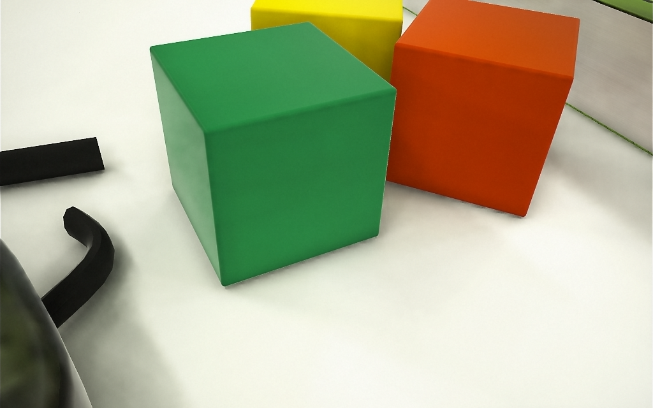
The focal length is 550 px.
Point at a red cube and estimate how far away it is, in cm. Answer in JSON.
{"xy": [495, 135], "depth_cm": 16.5}
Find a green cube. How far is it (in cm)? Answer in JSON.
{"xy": [263, 185], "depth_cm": 13.5}
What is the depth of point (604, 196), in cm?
19.0
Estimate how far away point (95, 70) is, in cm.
24.8
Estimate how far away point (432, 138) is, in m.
0.174
